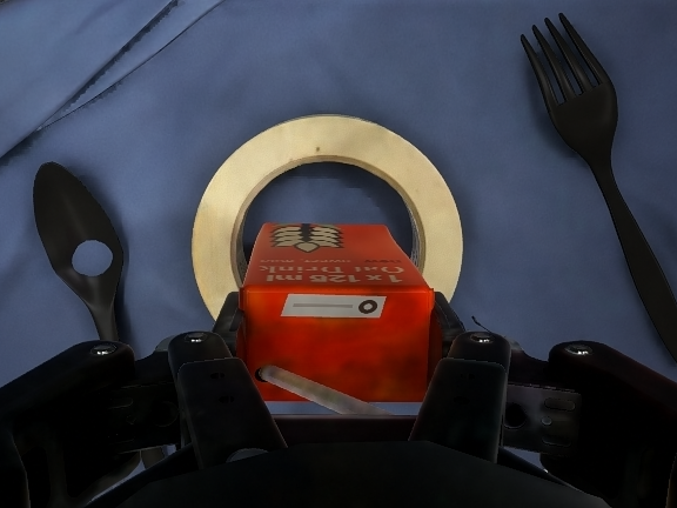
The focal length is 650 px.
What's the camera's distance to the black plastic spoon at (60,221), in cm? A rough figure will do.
29 centimetres

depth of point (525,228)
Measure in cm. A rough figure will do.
29 centimetres

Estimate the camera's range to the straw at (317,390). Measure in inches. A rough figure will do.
6 inches

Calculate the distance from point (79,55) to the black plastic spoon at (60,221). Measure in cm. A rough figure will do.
7 centimetres

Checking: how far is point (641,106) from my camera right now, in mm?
284 millimetres

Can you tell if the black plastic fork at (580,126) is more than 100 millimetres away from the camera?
yes

